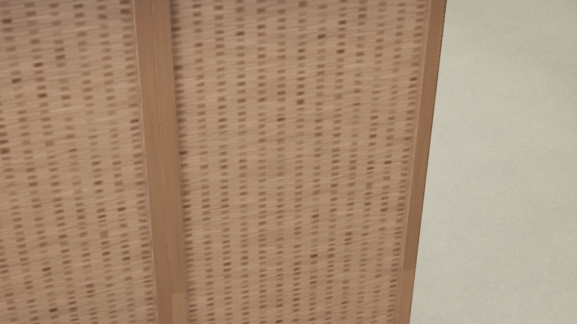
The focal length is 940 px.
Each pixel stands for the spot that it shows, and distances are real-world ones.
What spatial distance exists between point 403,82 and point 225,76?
12.97 inches

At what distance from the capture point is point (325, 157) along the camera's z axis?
67.54 inches

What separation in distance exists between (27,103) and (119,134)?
16.1cm

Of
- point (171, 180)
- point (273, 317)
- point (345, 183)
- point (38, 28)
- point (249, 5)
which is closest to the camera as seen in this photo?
point (38, 28)

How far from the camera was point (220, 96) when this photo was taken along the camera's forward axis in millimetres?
1578

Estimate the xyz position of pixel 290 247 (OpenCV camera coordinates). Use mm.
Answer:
(4, 164, 1808)

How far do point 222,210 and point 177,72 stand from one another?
30.2cm

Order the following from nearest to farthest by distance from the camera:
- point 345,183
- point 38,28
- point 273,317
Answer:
1. point 38,28
2. point 345,183
3. point 273,317

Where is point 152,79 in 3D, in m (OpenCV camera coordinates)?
(-0.217, -0.133, 1.508)

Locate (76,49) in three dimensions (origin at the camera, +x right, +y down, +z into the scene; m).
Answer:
(-0.326, -0.173, 1.449)

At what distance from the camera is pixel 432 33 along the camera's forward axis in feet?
5.312

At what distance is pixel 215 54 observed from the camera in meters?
1.531

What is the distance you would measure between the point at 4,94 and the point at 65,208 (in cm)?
24.3

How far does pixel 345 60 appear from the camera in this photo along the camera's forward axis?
1.612 meters

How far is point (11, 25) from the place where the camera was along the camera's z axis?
139.2 cm

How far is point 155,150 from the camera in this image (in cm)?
158.3

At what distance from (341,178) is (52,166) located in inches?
20.85

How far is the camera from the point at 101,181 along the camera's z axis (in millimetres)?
1593

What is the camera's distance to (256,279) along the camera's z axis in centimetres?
182.7

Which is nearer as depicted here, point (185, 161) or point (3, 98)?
point (3, 98)

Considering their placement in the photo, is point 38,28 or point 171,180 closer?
point 38,28

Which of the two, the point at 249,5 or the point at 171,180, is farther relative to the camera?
the point at 171,180

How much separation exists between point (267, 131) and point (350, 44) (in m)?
0.210
